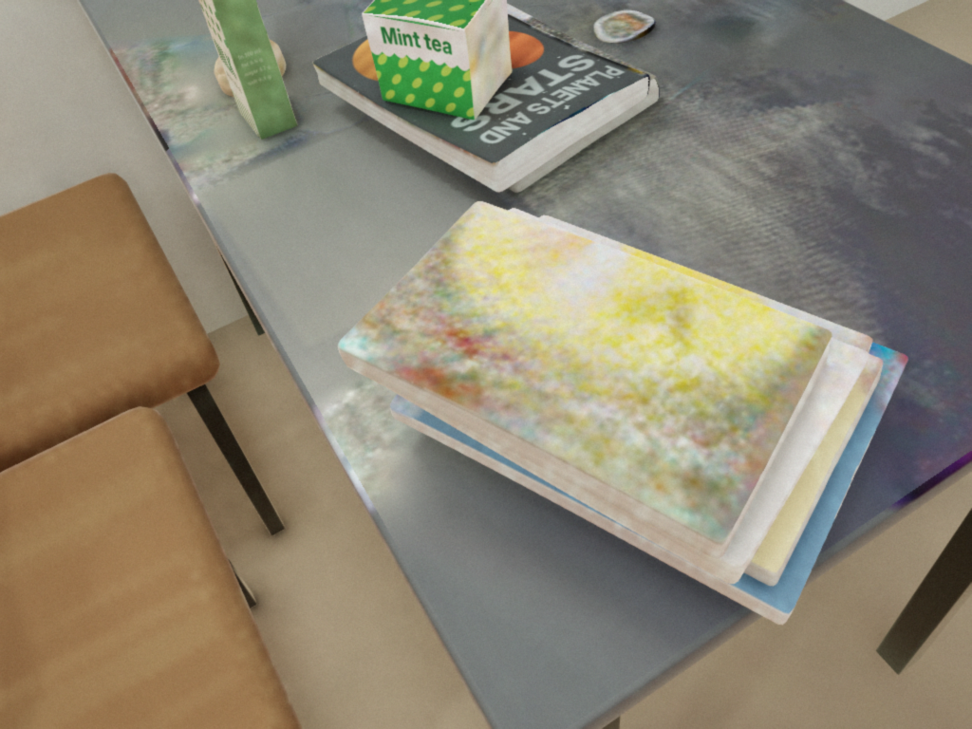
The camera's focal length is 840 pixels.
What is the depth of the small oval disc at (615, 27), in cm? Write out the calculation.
Real size ≈ 5.7 cm
Opposite edges: (593, 27), (654, 27)
Size in the image = 654 - 593 = 61 px
Depth = focal length * real size / size in the image = 840 * 5.7 / 61 = 78.5 cm
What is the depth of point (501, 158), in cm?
59.2
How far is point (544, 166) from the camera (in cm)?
65.4
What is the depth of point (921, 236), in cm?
58.1
